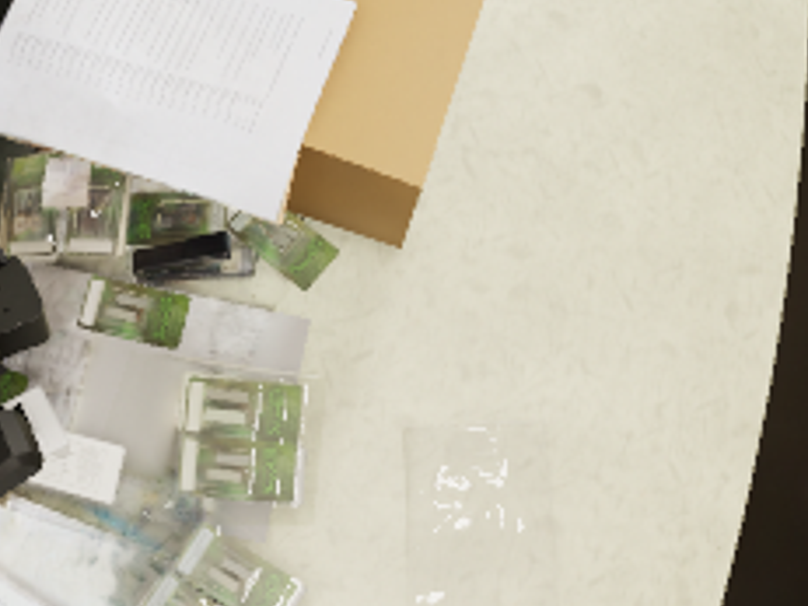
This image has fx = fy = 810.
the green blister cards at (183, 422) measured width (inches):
5.6
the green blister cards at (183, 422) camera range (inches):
27.5
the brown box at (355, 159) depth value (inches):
25.4
